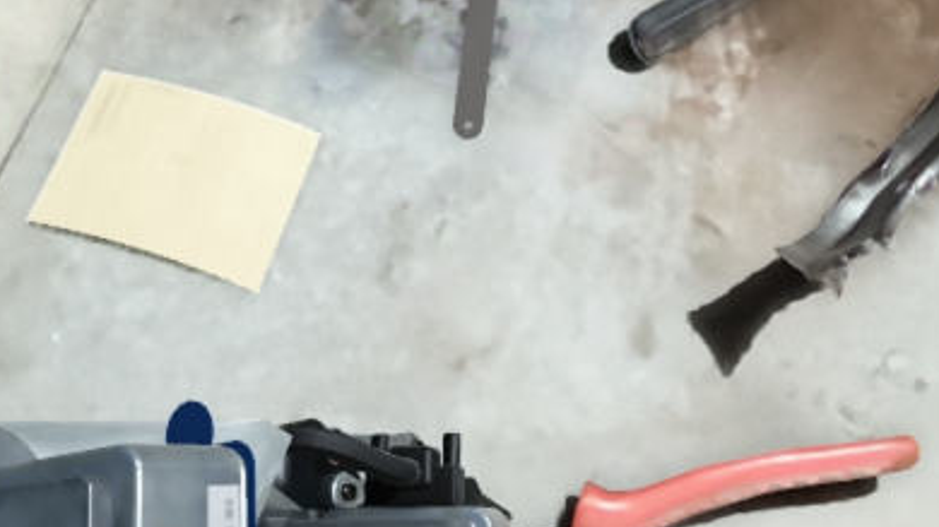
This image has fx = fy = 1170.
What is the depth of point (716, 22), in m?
0.48
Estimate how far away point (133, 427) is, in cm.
24.0
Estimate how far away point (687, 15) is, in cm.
47.5
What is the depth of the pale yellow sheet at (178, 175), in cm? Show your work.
True span ≈ 9.6 cm
Endpoints: (67, 140), (291, 211)
Span in pixels = √((291 − 67)² + (211 − 140)²) = 235 px
Depth = focal length × true span ÷ span in pixels = 1170 × 9.6 ÷ 235 = 47.8 cm
